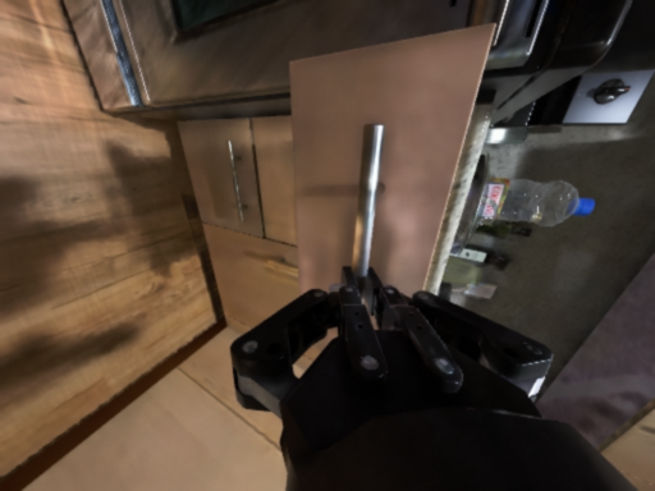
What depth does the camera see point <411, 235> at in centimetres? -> Roughly 15.7 cm.
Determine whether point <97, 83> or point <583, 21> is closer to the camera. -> Point <583, 21>.
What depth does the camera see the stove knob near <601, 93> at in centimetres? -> Roughly 49.0 cm.
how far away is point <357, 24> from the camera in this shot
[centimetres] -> Roughly 22.1 cm.
